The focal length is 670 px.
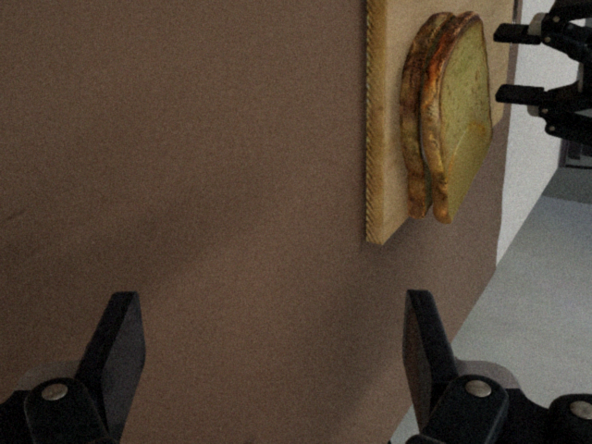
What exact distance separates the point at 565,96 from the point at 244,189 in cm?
33.7

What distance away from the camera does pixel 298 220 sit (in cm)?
42.9

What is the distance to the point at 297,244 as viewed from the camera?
43.5 cm

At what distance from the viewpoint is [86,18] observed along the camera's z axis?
9.79 inches

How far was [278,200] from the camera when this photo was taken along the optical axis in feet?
1.32

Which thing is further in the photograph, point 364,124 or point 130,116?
point 364,124

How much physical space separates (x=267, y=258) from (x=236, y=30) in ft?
0.45

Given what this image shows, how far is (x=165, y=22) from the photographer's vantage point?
285mm

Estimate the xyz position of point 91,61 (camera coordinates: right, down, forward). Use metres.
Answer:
(-0.077, -0.061, 0.255)

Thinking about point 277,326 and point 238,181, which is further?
point 277,326

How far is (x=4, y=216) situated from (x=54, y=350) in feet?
0.20

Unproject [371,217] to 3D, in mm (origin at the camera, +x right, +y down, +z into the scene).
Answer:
(58, -3, 519)

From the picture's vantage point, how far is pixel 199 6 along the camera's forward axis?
0.30 m

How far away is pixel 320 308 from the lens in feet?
1.60

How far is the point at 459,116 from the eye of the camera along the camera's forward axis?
51.6cm

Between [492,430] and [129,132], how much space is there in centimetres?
20.4

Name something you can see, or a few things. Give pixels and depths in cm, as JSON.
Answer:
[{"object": "bread slice", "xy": [448, 155], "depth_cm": 51.2}]

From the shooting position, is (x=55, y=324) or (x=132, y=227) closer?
(x=55, y=324)
